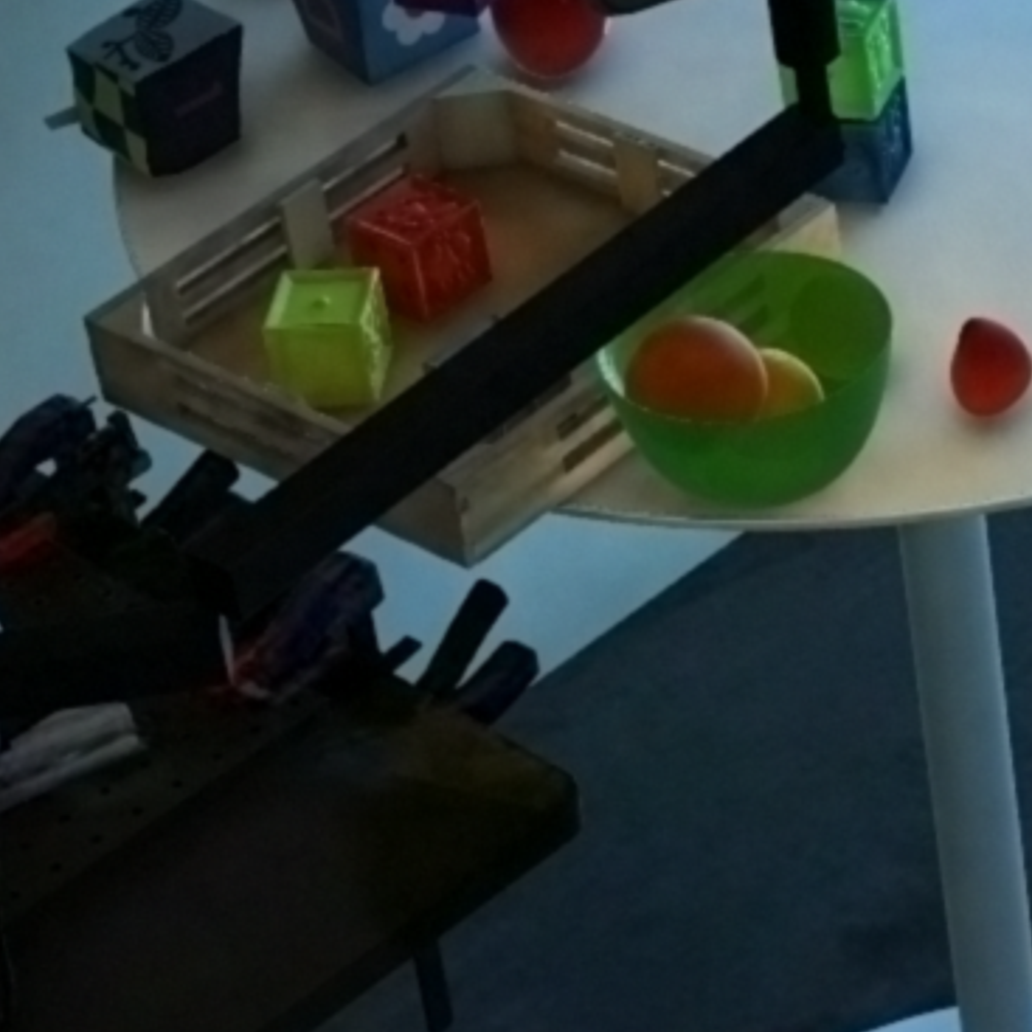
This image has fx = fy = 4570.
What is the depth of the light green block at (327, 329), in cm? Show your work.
Actual size ≈ 7.5 cm
Edges: (325, 270), (330, 407)
Size in pixels = sqrt((330 - 325)^2 + (407 - 270)^2) = 137 px
Depth = focal length * actual size / size in pixels = 4570 * 7.5 / 137 = 250.2 cm
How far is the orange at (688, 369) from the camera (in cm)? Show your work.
Actual size ≈ 7.0 cm
Edges: (624, 369), (764, 369)
Size in pixels = 764 - 624 = 140 px
Depth = focal length * actual size / size in pixels = 4570 * 7.0 / 140 = 228.5 cm
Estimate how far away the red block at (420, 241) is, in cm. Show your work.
Actual size ≈ 7.4 cm
Edges: (385, 190), (461, 300)
Size in pixels = sqrt((461 - 385)^2 + (300 - 190)^2) = 134 px
Depth = focal length * actual size / size in pixels = 4570 * 7.4 / 134 = 252.4 cm
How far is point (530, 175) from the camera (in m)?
2.629
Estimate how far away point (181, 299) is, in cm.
250.5
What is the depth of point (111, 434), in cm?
246.4
